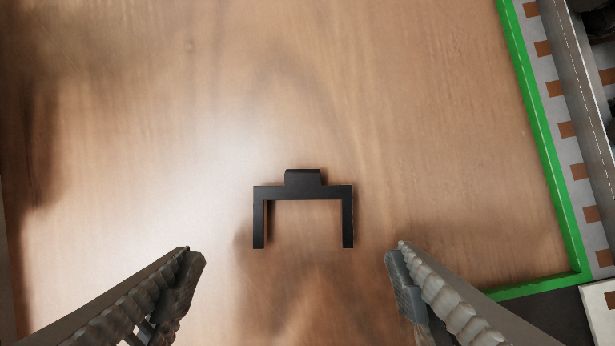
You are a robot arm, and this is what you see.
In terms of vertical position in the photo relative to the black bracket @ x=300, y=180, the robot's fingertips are further down.
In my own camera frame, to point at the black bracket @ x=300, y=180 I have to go up.
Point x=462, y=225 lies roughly 10 centimetres from the fingertips.
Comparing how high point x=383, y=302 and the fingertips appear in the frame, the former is lower.
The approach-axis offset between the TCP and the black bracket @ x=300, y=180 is 3 centimetres.
